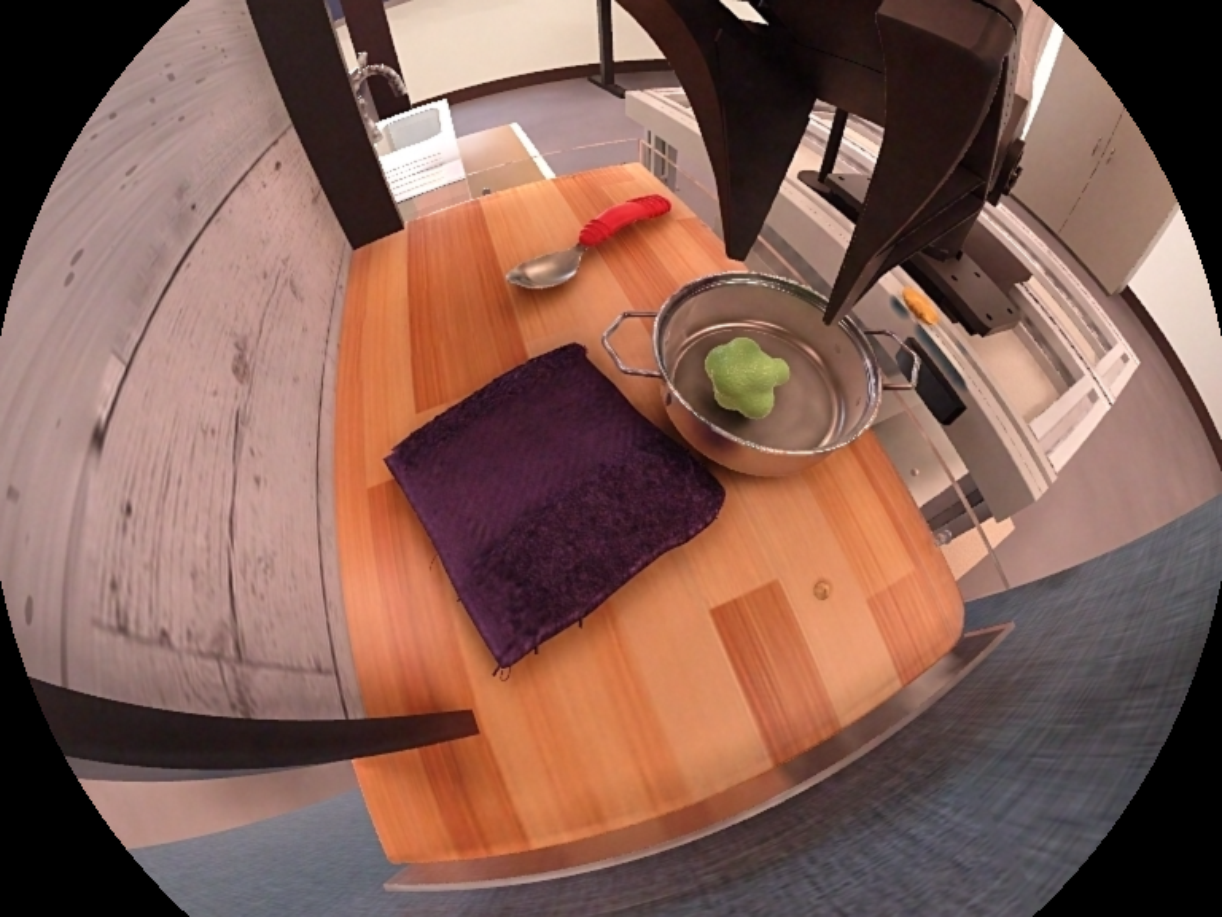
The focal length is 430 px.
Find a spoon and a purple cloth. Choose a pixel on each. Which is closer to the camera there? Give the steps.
Spoon: pixel (535, 273), depth ≈ 22.6 cm
Purple cloth: pixel (567, 448), depth ≈ 16.4 cm
Comparison: 16.4 < 22.6
Answer: purple cloth
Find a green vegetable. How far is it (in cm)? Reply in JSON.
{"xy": [740, 374], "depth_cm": 15.7}
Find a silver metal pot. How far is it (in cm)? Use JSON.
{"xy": [756, 303], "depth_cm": 19.3}
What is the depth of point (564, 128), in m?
1.522
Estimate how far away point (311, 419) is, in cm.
16.5
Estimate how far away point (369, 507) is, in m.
0.168
